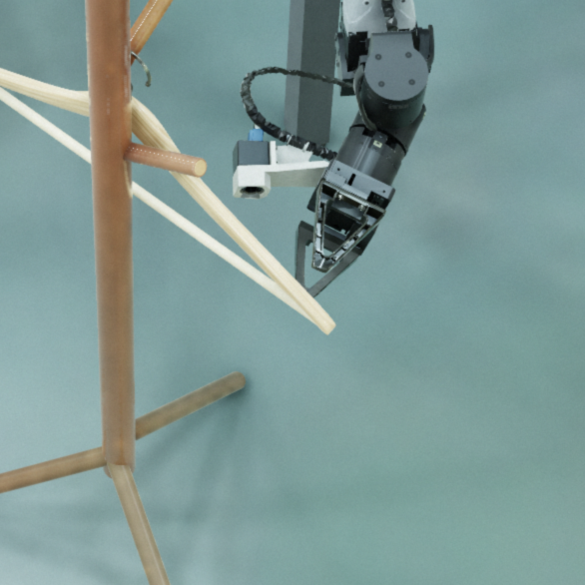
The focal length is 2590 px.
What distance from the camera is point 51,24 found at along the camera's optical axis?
10.867ft

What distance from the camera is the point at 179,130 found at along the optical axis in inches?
127.45

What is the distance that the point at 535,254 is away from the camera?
124.55 inches

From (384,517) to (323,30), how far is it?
0.57m

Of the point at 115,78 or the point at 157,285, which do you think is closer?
the point at 115,78

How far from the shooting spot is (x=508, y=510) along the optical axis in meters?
2.99

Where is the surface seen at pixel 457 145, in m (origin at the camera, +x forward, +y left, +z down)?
(3.240, -0.207, -0.185)

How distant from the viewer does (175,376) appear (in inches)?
120.55

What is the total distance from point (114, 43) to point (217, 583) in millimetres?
998

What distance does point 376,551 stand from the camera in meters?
2.96

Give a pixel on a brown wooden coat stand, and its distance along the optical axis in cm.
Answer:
(110, 45), 208.9 cm

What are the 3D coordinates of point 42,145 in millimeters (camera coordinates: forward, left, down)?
(3219, 312, -183)

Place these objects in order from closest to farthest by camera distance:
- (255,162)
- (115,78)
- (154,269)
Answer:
(115,78), (255,162), (154,269)

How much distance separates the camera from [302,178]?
233.2cm

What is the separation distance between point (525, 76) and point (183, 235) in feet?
1.63

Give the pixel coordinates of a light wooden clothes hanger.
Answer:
(197,187)

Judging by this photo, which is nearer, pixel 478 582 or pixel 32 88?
pixel 32 88

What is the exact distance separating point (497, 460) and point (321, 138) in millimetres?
476

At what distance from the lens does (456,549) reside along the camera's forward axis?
296.2 centimetres
